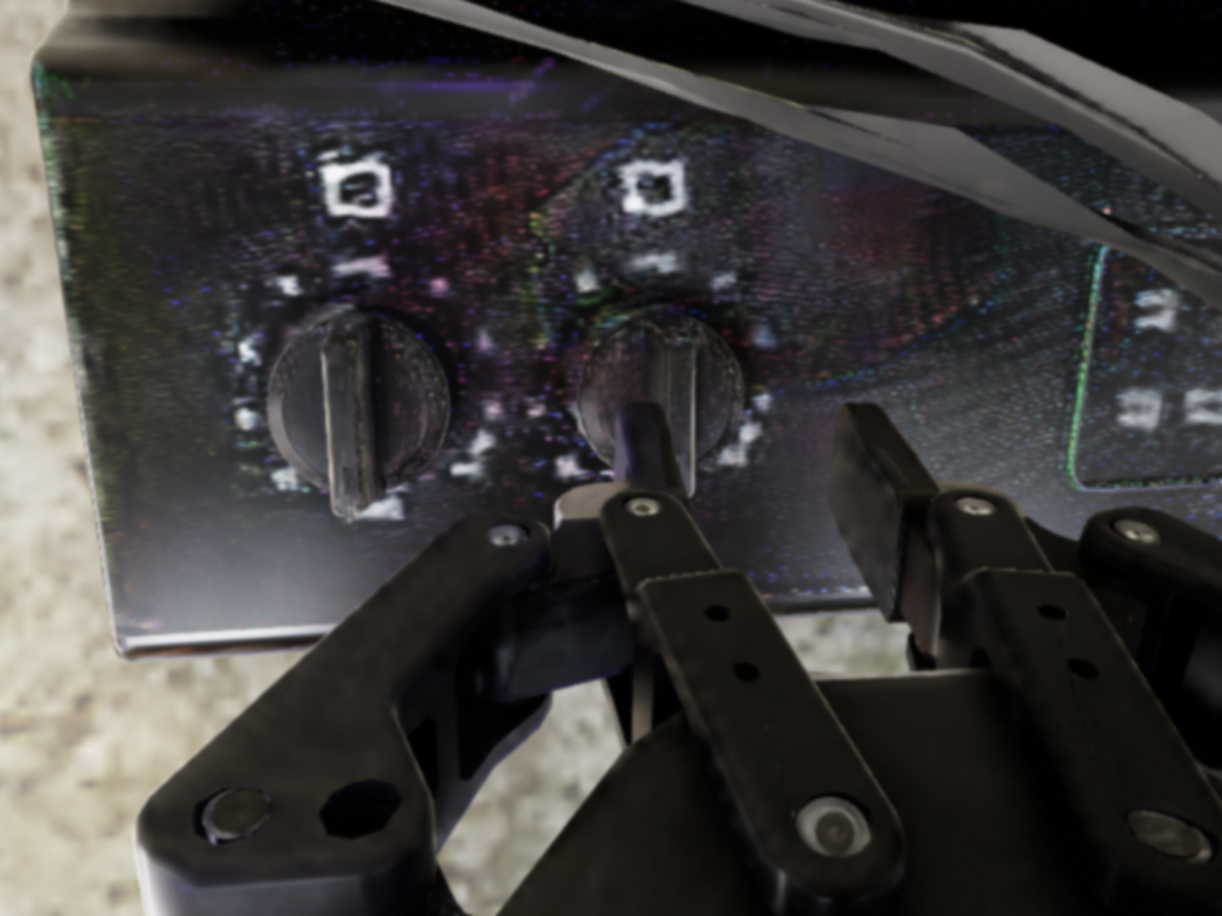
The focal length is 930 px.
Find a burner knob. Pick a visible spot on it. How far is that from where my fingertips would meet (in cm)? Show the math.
Where the fingertips would meet: at (743, 450), depth ≈ 17.1 cm
Burner knob: at (391, 391), depth ≈ 21.8 cm
Ahead = object depth − fingertip depth = 21.8 − 17.1 = 4.7 cm
Right of the fingertips ≈ -7.5 cm
Down from the fingertips ≈ -0.9 cm
Distance = √(ahead² + right² + down²) = √(4.7² + (-7.5)² + (-0.9)²) = 8.9 cm
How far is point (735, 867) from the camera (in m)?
0.074
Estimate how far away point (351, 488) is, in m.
0.205
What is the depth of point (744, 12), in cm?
8.5
